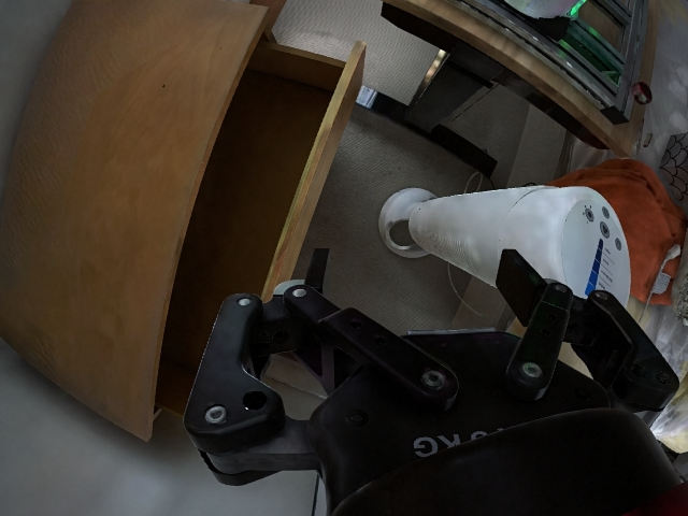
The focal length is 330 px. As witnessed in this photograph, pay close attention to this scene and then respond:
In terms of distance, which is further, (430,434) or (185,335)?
(185,335)

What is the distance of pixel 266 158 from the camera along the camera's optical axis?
638 mm

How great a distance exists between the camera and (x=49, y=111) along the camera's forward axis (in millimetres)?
401

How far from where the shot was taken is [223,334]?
0.294ft

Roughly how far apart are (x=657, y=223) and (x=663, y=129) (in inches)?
10.11

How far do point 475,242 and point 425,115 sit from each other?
61.4cm

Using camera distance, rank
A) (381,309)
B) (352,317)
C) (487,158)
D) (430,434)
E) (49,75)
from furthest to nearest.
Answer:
(381,309) → (487,158) → (49,75) → (352,317) → (430,434)

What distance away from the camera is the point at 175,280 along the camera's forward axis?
0.673 metres

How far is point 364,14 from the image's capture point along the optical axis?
1067 mm

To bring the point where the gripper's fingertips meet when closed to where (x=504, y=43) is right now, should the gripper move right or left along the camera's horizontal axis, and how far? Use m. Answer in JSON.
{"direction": "right", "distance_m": 0.205}

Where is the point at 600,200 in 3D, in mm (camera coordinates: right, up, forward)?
(241, 54, 242)

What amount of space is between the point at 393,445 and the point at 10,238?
0.801 m

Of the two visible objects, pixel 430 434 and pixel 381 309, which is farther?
pixel 381 309

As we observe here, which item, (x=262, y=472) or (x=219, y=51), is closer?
(x=262, y=472)

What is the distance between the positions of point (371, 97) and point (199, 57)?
0.709m

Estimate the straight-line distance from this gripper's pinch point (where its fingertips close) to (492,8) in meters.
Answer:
0.430

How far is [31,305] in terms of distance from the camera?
452 mm

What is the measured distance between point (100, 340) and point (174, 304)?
0.230 m

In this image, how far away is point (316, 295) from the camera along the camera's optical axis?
109 millimetres

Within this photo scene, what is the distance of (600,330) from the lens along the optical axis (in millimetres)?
103

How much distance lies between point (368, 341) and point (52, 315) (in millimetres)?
684

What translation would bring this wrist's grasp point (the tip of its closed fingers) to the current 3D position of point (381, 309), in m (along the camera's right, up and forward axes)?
(0.104, -0.195, 1.064)

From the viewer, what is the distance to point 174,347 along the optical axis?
0.695 metres

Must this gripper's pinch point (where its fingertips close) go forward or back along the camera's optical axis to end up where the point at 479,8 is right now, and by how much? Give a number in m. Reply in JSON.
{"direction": "forward", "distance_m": 0.184}

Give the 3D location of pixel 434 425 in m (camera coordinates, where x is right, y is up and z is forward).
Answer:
(0.020, -0.037, 0.065)

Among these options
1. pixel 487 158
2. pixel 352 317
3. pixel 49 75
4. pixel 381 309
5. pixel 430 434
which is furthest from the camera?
pixel 381 309

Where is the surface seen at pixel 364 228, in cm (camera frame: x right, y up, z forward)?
(7.6, 10.7, 119.2)
